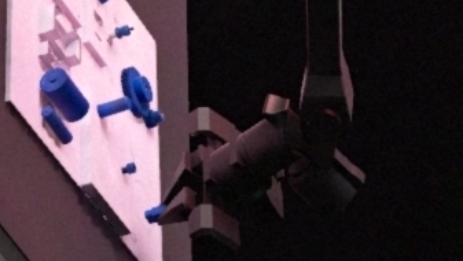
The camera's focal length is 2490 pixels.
Does the large blue cylinder seen at (57, 95) have a width larger than 0.06 meters? (Y/N)
N

how long the large blue cylinder seen at (57, 95) is?
about 0.07 meters

